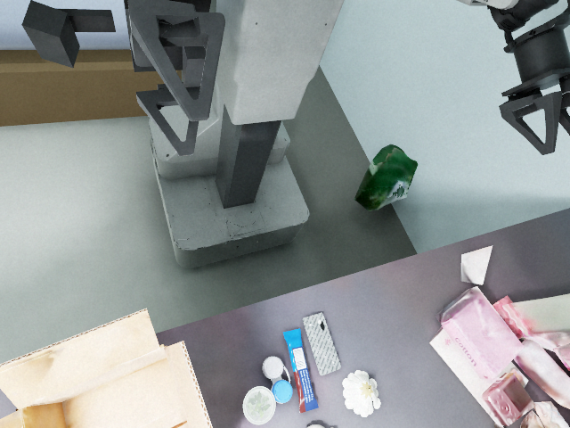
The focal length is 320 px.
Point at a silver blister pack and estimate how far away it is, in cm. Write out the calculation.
Position in the image: (323, 342)
Edges: (310, 347), (332, 340)
Size in the image = sqrt((332 - 310)^2 + (347 - 340)^2) = 23 px
Physical size ≈ 3.8 cm
Distance = focal length * physical size / size in the image = 320 * 3.8 / 23 = 52.9 cm
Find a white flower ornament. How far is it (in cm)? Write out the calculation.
Position in the image: (357, 397)
Edges: (344, 397), (377, 390)
Size in the image = sqrt((377 - 344)^2 + (397 - 390)^2) = 34 px
Physical size ≈ 5.3 cm
Distance = focal length * physical size / size in the image = 320 * 5.3 / 34 = 49.9 cm
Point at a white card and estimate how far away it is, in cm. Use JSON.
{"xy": [476, 266], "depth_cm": 66.5}
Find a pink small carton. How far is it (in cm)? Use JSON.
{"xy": [492, 347], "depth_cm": 55.6}
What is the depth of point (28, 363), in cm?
28.7
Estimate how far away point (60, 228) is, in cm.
121.1
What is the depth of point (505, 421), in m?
0.52
